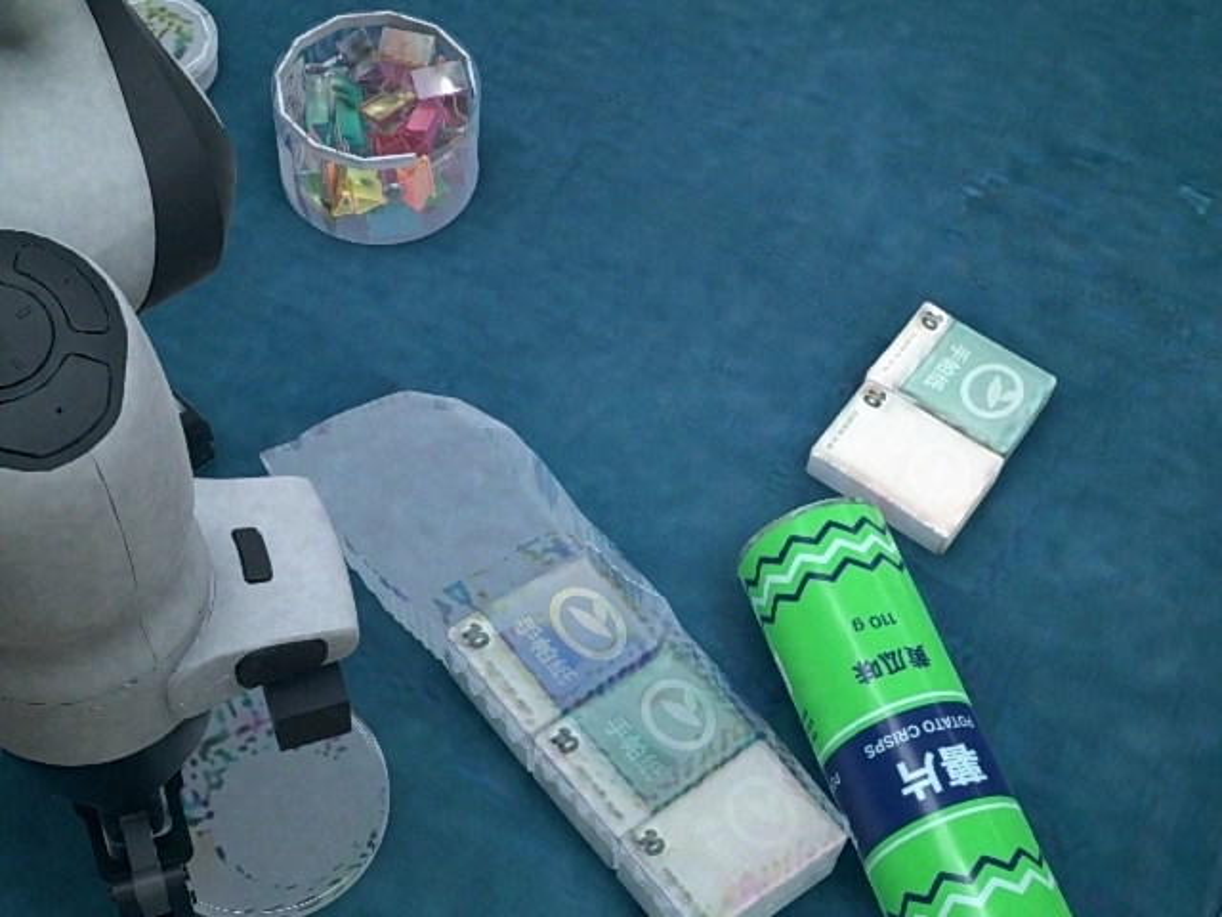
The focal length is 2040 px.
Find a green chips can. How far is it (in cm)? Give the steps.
Pixel: (856, 598)
Endpoints: (820, 765), (968, 696)
Size in the image = √((968 − 820)² + (765 − 696)²) = 163 px
Actual size ≈ 6.5 cm
Distance from the camera = focal length × actual size / size in the image = 2040 × 6.5 / 163 = 81.3 cm
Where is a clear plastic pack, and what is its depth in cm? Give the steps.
Pixel: (592, 713)
Endpoints: (483, 716), (645, 576)
Size in the image = √((645 − 483)² + (716 − 576)²) = 214 px
Actual size ≈ 8.9 cm
Distance from the camera = focal length × actual size / size in the image = 2040 × 8.9 / 214 = 84.8 cm
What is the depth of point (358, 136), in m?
0.97
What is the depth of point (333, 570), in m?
0.67
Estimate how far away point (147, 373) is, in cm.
54.6
